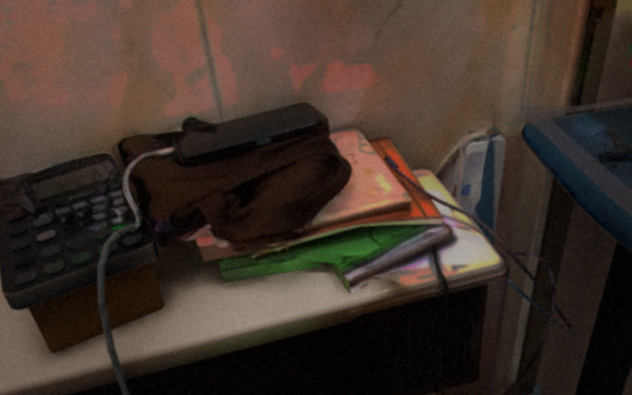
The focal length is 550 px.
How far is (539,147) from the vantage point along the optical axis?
0.60m

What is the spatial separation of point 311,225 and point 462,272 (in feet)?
0.56

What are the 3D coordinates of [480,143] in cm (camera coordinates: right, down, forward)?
(22.4, -7.3, 74.7)

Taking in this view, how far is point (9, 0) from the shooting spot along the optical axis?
57.4 centimetres

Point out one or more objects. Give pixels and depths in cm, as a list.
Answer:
- black flat box [305,124]: 62.7 cm

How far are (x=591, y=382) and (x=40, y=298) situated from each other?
719 mm

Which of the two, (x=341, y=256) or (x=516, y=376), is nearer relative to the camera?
(x=341, y=256)

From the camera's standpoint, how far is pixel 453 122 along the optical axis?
746 mm

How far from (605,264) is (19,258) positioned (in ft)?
2.60

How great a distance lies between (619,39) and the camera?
0.63 meters

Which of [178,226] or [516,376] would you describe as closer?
[178,226]

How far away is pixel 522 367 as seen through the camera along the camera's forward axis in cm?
95.2

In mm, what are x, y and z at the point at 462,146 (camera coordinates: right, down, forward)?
(201, -71, 756)

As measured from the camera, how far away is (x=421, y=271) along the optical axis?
1.942 ft

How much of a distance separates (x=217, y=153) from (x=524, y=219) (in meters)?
0.47

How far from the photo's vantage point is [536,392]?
3.266 ft

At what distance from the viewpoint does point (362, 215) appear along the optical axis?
22.72 inches

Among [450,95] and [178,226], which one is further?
[450,95]
